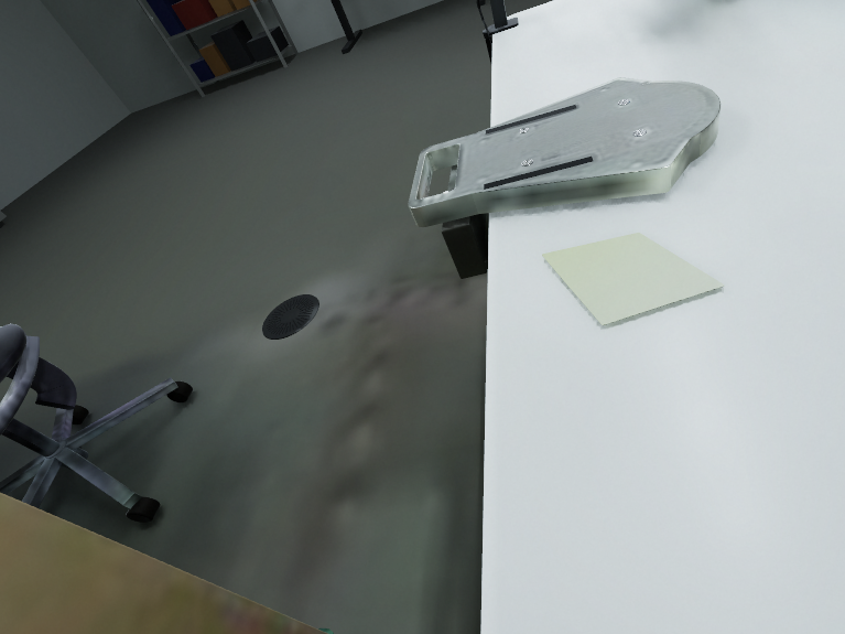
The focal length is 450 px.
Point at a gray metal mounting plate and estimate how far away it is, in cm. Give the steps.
Position in the image: (543, 147)
Edges: (419, 227), (716, 93)
Span in pixels = sqrt((716 - 419)**2 + (227 - 93)**2) = 326 px
Physical span ~ 28.2 cm
Depth = focal length * physical span / span in pixels = 450 * 28.2 / 326 = 38.9 cm
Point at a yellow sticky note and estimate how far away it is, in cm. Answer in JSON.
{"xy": [642, 285], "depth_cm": 29.2}
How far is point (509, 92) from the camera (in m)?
0.587
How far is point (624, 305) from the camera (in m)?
0.285
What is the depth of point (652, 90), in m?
0.427
